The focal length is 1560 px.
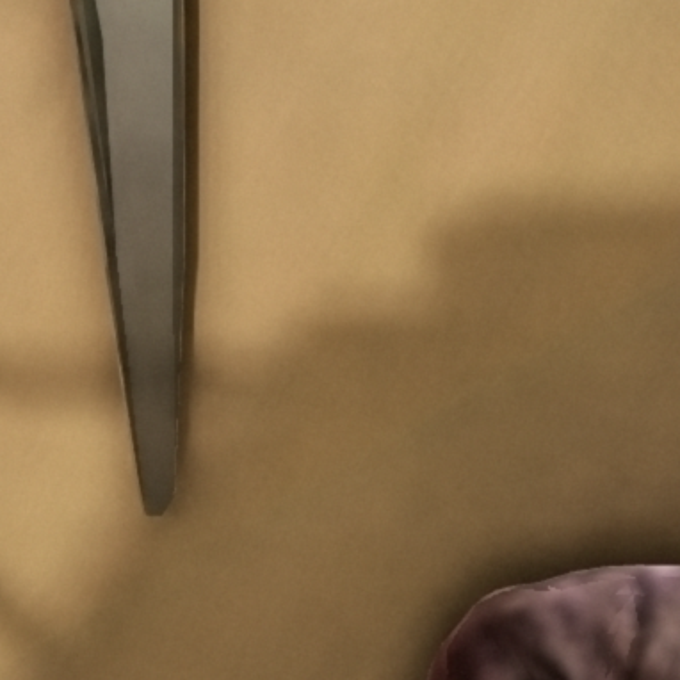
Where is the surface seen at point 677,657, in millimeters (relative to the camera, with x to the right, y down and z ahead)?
(47, 44, 217)

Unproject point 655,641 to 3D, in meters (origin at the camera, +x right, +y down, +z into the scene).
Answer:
(0.043, 0.042, 0.215)

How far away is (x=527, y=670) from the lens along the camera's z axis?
224 millimetres

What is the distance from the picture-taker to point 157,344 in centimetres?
21.4

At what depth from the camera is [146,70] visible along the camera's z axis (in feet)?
0.67

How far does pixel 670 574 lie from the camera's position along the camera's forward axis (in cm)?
21.8

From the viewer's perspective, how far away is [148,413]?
21.7cm

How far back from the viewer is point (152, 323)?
21.4cm

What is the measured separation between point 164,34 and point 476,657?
97mm

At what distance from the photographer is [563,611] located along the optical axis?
0.22 metres

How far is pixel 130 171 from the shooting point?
20.8 cm

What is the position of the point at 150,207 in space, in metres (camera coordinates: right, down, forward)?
(-0.025, -0.018, 0.209)

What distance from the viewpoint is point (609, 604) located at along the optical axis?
218 millimetres
